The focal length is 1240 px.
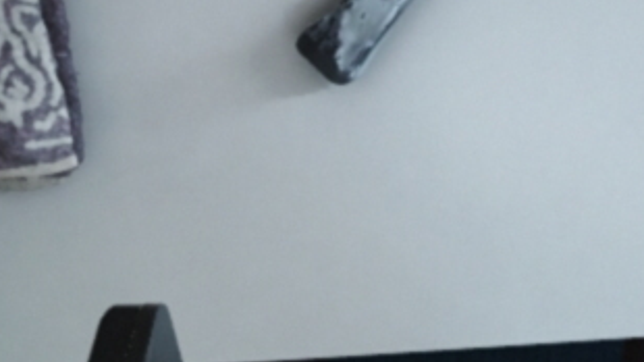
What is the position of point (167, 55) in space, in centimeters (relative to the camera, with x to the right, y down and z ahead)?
(-7.5, -6.1, 62.1)

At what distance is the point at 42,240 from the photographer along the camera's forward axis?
67.0 cm

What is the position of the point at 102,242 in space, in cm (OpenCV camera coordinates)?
(-11.2, 3.2, 65.9)

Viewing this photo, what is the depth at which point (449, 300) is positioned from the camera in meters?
0.60

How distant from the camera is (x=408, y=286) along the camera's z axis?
61.0cm

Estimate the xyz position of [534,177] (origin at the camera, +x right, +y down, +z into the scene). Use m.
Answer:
(0.100, -0.002, 0.575)

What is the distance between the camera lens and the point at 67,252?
2.189 feet

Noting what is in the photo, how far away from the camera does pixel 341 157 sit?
60.4 centimetres

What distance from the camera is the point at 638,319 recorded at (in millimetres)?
575

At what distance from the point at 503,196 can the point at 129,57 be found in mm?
197

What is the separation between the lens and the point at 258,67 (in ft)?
1.99

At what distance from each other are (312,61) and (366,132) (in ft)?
0.15

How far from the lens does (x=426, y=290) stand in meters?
0.61

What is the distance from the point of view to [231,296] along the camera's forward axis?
0.64 metres
